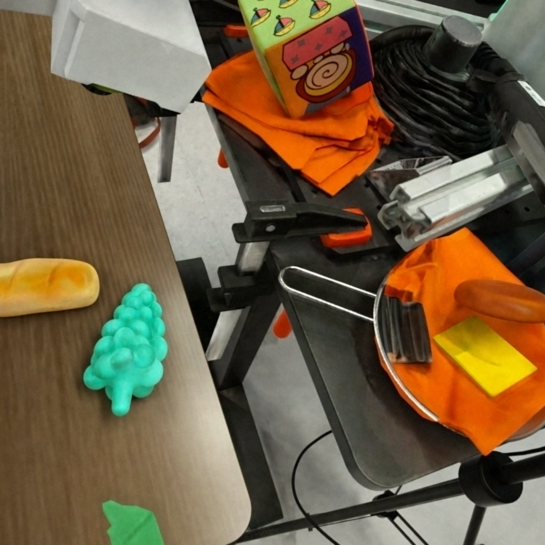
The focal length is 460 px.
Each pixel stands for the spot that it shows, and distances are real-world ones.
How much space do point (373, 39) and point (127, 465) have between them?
1.343 feet

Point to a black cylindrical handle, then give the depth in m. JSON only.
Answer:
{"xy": [518, 117], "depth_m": 0.377}

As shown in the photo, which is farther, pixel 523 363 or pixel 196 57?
pixel 523 363

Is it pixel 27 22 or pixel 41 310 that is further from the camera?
pixel 27 22

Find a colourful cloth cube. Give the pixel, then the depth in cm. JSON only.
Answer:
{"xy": [314, 1], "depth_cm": 33.7}

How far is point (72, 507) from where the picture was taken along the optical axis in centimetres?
23.6

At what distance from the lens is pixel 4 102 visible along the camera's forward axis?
0.370 meters

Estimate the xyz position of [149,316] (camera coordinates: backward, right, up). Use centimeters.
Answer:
(-27.1, -7.3, -2.6)

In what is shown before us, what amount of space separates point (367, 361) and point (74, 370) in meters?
0.187

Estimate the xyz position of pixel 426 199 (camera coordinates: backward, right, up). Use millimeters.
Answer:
(-359, 120, 57)

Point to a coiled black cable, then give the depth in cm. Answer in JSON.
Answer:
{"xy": [387, 90], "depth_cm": 42.3}

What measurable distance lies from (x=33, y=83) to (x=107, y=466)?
12.65 inches

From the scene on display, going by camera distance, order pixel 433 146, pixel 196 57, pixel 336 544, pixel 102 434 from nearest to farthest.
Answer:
pixel 196 57 → pixel 102 434 → pixel 433 146 → pixel 336 544

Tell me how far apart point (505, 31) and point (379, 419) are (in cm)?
38.9

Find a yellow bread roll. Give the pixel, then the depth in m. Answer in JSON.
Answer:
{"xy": [52, 281], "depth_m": 0.273}

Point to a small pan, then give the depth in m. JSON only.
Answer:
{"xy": [377, 317], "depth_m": 0.308}

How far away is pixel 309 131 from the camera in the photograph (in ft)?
1.283

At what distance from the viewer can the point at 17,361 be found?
0.875ft

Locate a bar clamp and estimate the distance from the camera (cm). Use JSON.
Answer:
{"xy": [328, 223], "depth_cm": 33.8}

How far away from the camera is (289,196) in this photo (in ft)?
1.249

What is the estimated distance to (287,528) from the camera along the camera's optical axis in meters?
0.757

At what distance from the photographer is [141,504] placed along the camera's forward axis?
24.4 cm

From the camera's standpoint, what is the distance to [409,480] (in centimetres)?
27.8
